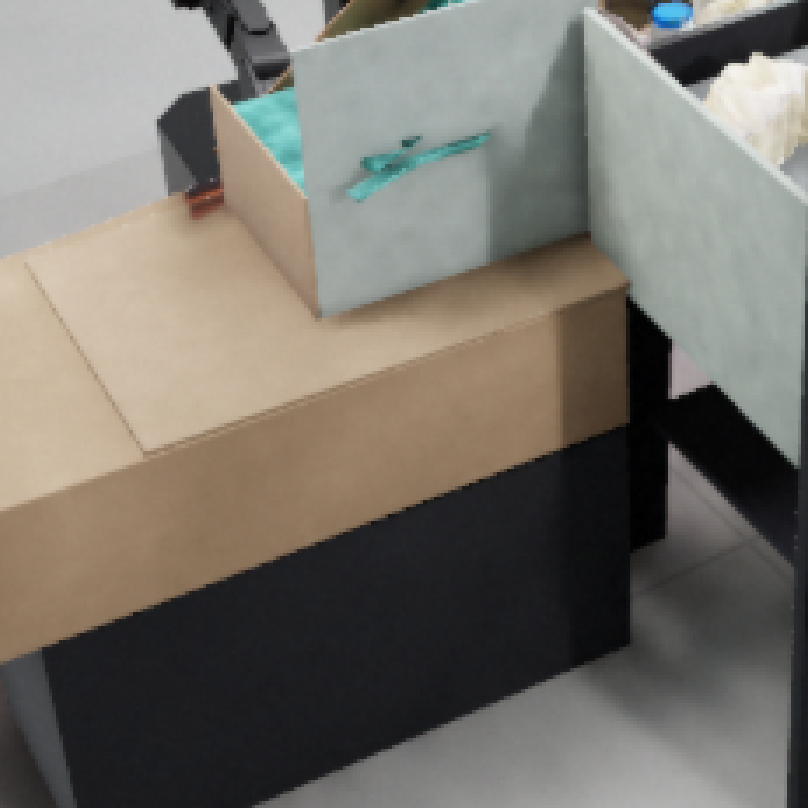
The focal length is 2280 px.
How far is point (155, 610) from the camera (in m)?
2.600
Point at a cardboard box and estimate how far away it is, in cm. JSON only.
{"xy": [383, 33], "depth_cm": 252.7}
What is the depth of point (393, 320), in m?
2.682
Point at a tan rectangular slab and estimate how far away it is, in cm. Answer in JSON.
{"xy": [173, 288], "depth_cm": 272.8}
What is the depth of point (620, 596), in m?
3.024
